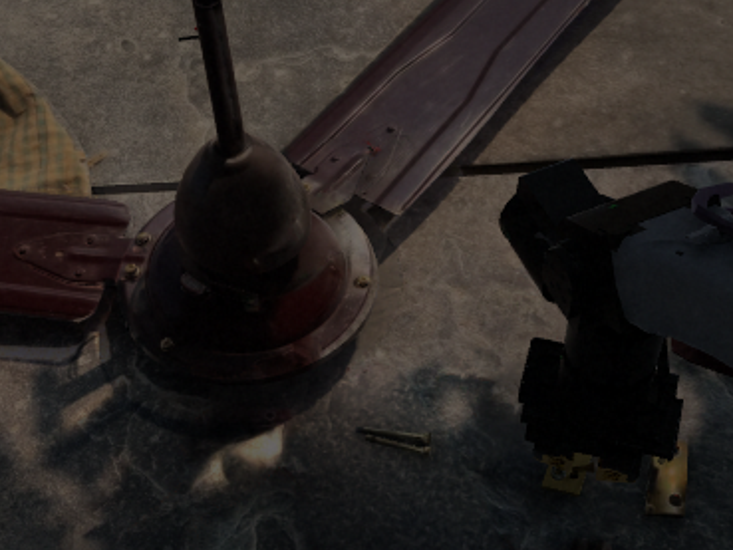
how far away is point (229,187) from the camera in this shot Answer: Its depth is about 36.6 inches.
how far away is point (648,273) from the camera in this shot Answer: Its depth is about 25.9 inches.
how far away is point (469,137) from the camera in this shot Answer: Its depth is about 44.0 inches.
how far away is the fan motor hub at (191,284) from the camera in this shot Answer: Its depth is about 38.7 inches.
how far away is the stained metal bracket plate at (660,489) from the camera in this shot Answer: Its depth is about 37.9 inches.
how far away is point (453,24) from the camera in this shot Answer: Its depth is about 46.9 inches.
Which of point (600,227) and point (223,304) is at the front, depth-wise? Answer: Point (600,227) is closer to the camera.
Report the depth value at point (277,259). Answer: Depth: 38.0 inches.
